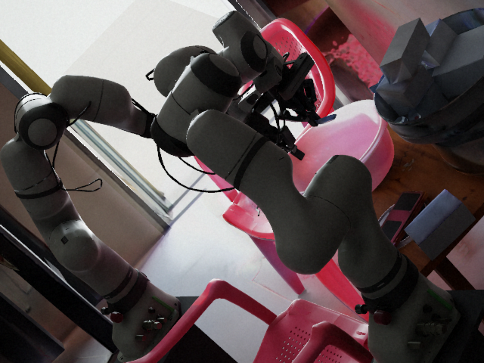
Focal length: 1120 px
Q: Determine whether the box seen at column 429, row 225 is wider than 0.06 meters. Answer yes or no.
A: yes
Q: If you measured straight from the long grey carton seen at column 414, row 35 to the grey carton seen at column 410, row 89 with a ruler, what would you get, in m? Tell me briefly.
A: roughly 0.13 meters
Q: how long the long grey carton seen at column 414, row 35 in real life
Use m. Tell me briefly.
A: Approximately 0.16 meters.
